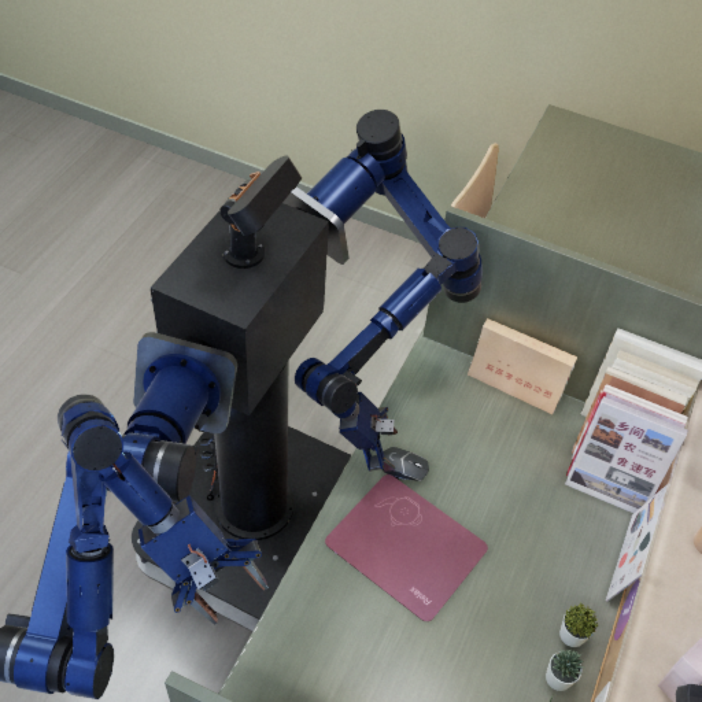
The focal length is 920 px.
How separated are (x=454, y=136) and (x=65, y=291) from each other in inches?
55.43

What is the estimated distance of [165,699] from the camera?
2312 millimetres

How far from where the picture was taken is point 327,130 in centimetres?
320.6

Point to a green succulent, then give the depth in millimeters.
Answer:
(560, 671), 1622 millimeters

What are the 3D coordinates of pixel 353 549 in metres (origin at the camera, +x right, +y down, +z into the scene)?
(0.004, 0.387, 1.800)

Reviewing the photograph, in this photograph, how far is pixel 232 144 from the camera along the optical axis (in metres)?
3.459

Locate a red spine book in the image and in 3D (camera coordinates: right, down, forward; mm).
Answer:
[676,421], at (617, 134, 1744)

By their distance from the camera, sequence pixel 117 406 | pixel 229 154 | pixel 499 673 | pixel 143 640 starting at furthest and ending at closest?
pixel 229 154 → pixel 117 406 → pixel 143 640 → pixel 499 673

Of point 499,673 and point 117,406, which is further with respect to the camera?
point 117,406

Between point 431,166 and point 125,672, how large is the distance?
184.1cm

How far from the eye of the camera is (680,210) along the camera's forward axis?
97.69 inches

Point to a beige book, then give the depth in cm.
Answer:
[539, 365], 198.7 cm

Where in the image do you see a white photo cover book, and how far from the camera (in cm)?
[639,447], 179.2 cm

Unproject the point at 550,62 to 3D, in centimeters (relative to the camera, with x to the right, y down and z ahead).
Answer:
(57.4, -83.0, 265.0)

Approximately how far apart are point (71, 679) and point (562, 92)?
7.027ft

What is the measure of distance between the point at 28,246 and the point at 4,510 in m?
1.062

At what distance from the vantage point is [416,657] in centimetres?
167.7

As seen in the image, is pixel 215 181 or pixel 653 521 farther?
pixel 215 181

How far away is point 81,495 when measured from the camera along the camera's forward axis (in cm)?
115.9

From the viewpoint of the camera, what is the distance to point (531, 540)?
1.837 metres

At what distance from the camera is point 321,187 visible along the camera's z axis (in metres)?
1.753
